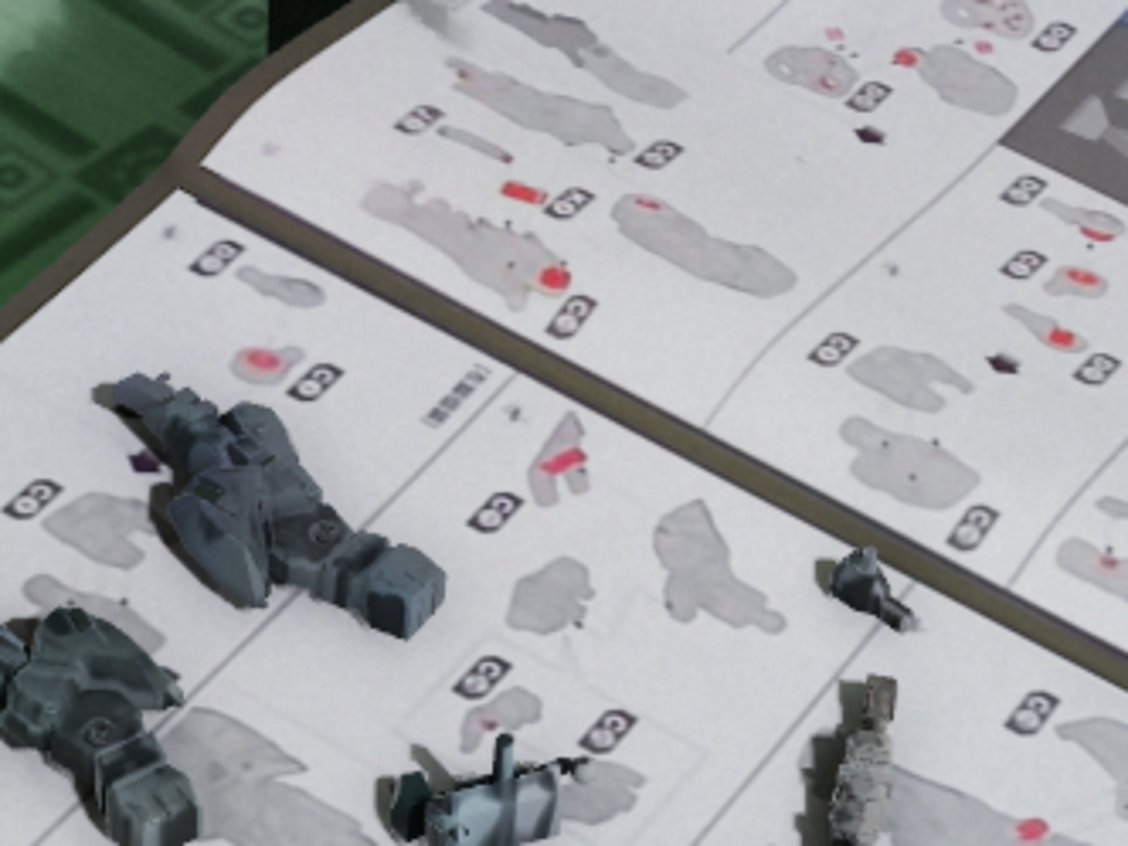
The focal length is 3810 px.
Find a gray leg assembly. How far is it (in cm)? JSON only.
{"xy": [239, 507], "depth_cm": 63.6}
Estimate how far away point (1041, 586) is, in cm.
65.5
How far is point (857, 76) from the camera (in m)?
0.754
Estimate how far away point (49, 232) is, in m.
1.115
